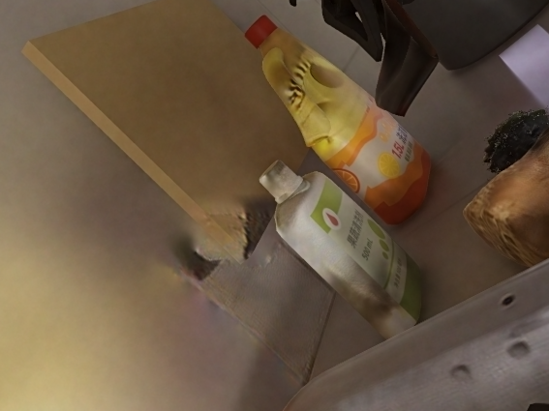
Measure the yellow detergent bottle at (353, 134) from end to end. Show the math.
Physical size ≈ 26.4 cm
Edge pixels: (261, 44), (422, 202)
Size in pixels = √((422 - 261)² + (202 - 44)²) = 226 px
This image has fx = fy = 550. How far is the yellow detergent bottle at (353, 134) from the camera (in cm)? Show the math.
Depth = focal length · physical size / size in pixels = 550 · 26.4 / 226 = 64.2 cm
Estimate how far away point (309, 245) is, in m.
0.430
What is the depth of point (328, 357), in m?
0.510
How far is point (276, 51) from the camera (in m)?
0.643
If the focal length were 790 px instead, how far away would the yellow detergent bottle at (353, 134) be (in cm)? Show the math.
Depth = focal length · physical size / size in pixels = 790 · 26.4 / 226 = 92.3 cm
